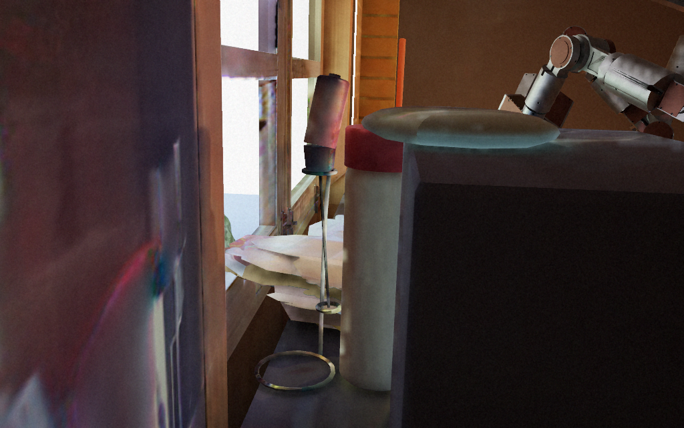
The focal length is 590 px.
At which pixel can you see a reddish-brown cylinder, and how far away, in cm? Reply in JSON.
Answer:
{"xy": [323, 110], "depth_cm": 48.1}

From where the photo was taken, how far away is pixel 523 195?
184 mm

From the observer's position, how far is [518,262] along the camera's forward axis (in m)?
0.188

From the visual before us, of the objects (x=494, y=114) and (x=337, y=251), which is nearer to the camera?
(x=494, y=114)

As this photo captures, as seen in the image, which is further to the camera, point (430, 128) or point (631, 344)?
point (430, 128)

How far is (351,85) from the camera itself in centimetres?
181.8

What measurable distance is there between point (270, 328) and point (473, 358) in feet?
3.119

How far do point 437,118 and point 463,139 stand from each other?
2.3cm

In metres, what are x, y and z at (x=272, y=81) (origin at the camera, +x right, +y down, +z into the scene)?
(-0.125, -0.238, 1.062)

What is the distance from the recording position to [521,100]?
4.078ft

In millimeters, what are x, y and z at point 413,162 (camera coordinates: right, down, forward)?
(29, -21, 240)

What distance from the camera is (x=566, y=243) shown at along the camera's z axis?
0.607 feet

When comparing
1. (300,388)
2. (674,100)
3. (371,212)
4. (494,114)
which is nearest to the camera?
(494,114)

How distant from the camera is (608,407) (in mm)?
196

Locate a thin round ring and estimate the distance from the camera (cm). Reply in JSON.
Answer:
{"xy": [268, 386], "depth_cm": 49.6}

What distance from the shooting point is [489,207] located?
18.5 centimetres

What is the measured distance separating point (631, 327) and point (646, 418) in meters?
0.033

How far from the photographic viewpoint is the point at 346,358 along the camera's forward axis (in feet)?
1.649

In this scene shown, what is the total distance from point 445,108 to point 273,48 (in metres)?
0.766
